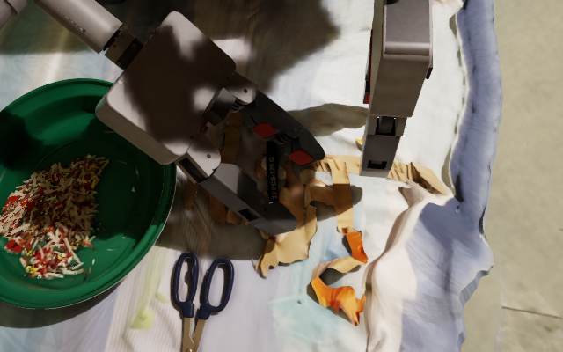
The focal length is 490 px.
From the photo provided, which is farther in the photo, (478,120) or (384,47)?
(478,120)

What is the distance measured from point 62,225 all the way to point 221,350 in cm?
31.7

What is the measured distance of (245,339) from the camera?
2.308 feet

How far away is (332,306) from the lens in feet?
2.281

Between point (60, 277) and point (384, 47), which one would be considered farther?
point (60, 277)

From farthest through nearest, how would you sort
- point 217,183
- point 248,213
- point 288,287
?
1. point 288,287
2. point 248,213
3. point 217,183

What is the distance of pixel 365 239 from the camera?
0.733 metres

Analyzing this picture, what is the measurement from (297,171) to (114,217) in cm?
30.0

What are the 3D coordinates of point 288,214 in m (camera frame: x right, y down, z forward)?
(0.009, 0.053, 0.676)

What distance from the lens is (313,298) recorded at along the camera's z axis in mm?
712

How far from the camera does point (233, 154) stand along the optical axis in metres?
0.760

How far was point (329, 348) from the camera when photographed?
0.684 meters

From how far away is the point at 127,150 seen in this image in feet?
2.676

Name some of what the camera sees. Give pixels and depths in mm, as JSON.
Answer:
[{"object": "tan card scrap", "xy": [320, 191], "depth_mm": 746}, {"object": "wavy-patterned card strip", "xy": [420, 177], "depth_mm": 731}, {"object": "curled orange-tan card strip", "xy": [344, 300], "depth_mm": 684}]

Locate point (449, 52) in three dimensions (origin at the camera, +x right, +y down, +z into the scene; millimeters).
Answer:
(280, -206, 816)

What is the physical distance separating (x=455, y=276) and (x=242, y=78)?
0.402m

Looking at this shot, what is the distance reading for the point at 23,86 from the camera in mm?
882

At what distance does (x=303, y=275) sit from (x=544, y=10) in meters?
0.610
